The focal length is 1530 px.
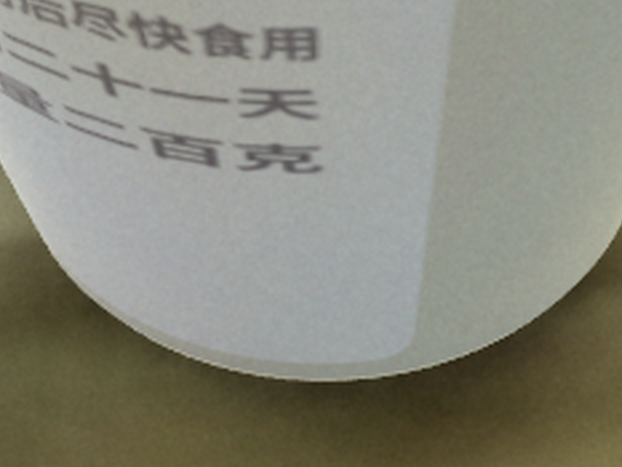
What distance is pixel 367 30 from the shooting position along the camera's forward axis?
0.346 ft

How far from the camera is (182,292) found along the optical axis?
0.14 metres

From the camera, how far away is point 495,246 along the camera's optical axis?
136mm

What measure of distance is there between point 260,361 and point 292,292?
0.01 metres

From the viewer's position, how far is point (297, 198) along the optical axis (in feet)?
0.40

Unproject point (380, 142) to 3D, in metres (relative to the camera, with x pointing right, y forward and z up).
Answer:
(0.005, 0.117, 0.007)

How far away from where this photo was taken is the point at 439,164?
0.12 meters

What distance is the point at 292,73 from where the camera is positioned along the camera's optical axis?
10.9 centimetres

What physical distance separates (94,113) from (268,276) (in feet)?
0.08

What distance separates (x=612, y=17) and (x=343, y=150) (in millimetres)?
22

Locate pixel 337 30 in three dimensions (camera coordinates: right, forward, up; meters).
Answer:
(0.002, 0.105, 0.014)

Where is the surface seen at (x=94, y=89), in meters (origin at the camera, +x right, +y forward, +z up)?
(-0.016, 0.117, 0.011)

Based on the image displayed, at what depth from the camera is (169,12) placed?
105 mm

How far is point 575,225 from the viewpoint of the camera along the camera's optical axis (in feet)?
0.47

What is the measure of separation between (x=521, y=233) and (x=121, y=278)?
1.51 inches

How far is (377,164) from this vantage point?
119 millimetres
